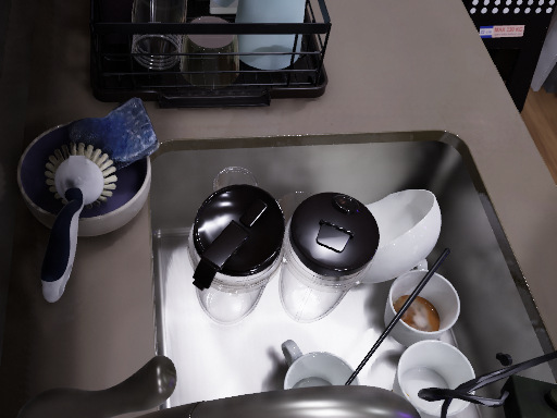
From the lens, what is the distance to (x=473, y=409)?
0.751m

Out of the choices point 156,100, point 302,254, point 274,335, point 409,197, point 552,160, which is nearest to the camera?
point 302,254

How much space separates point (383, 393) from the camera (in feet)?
1.268

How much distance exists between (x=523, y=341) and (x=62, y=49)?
65.5 cm

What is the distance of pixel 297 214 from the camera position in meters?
0.644

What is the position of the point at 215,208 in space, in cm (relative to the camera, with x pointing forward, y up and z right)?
(63.6, 0.1, -6.6)

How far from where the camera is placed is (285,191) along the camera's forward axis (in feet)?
2.693

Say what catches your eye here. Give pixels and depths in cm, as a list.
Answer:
- clear blender cup [318,299]: 68.7 cm
- faucet handle [65,405]: 34.7 cm
- black dish rack [319,28]: 67.8 cm
- scrub brush [85,185]: 58.9 cm

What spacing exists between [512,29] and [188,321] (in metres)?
1.573

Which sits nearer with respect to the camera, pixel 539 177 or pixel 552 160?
pixel 539 177

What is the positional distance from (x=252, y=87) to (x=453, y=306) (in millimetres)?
375

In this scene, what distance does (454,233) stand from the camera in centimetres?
81.8

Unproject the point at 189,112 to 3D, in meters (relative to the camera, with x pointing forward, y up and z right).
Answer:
(0.732, 0.116, -0.107)

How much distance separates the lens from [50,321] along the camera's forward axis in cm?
56.2

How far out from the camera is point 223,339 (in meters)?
0.774

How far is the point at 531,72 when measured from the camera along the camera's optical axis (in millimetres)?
2018

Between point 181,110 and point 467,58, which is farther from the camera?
point 467,58

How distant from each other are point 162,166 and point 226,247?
0.183 m
